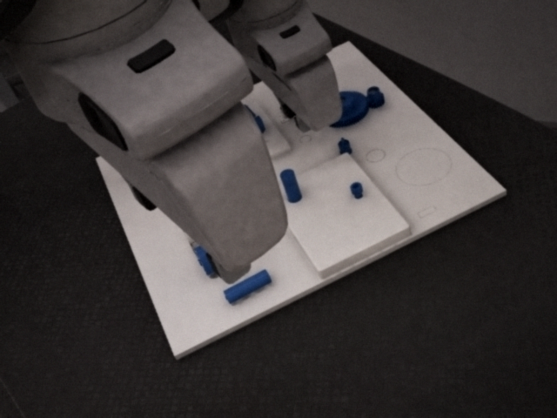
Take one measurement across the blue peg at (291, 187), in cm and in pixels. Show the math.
True size ~ 4.0 cm
Edge pixels: (285, 169), (296, 202)
Size in pixels = sqrt((296 - 285)**2 + (202 - 169)**2) = 35 px
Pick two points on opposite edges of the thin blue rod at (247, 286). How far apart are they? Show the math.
True size ~ 5.1 cm
Edge pixels: (225, 298), (269, 275)
Size in pixels = sqrt((269 - 225)**2 + (298 - 275)**2) = 50 px
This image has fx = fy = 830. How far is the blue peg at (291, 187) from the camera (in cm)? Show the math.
Distance = focal length * true size / size in pixels = 830 * 4.0 / 35 = 94.9 cm
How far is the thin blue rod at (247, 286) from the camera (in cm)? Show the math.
Distance = focal length * true size / size in pixels = 830 * 5.1 / 50 = 84.7 cm
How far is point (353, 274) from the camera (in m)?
0.85
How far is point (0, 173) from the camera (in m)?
1.16
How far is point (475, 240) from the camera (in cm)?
84.1
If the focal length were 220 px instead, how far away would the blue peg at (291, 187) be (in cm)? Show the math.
Distance = focal length * true size / size in pixels = 220 * 4.0 / 35 = 25.1 cm
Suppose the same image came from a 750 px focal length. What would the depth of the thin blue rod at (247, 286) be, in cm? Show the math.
Distance = focal length * true size / size in pixels = 750 * 5.1 / 50 = 76.5 cm
